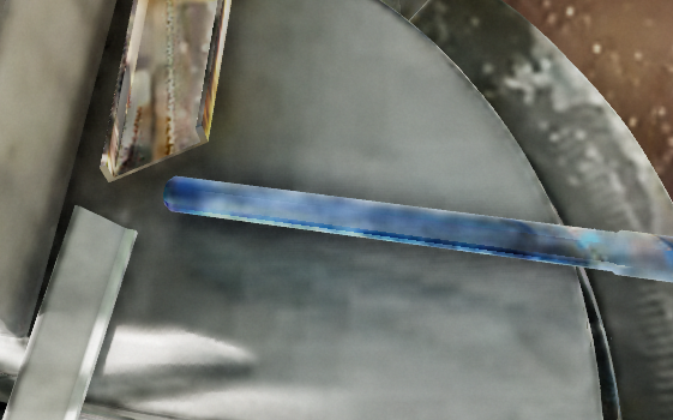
[request] For the log: distance between the short metal channel offcut at pixel x=151, y=130 and the thin blue strip at pixel x=528, y=241? Use a full sentence.
[reply] The straight-line distance between the short metal channel offcut at pixel x=151, y=130 and the thin blue strip at pixel x=528, y=241 is 0.091 m.
[request] For the log: distance between the spot at x=424, y=377 and the spot at x=640, y=337? Use a full sentence.
[reply] The straight-line distance between the spot at x=424, y=377 and the spot at x=640, y=337 is 0.059 m.
[request] For the log: distance between the spot at x=472, y=148 and the spot at x=216, y=219? Use a full sentence.
[reply] The straight-line distance between the spot at x=472, y=148 and the spot at x=216, y=219 is 0.060 m.
[request] For the log: distance between the spot at x=671, y=255 and the spot at x=70, y=353? Use a full sentence.
[reply] The straight-line distance between the spot at x=671, y=255 and the spot at x=70, y=353 is 0.126 m.
[request] the depth at the short metal channel offcut at pixel x=151, y=130? Use a full sentence.
[reply] The camera sees the short metal channel offcut at pixel x=151, y=130 at a depth of 0.290 m.
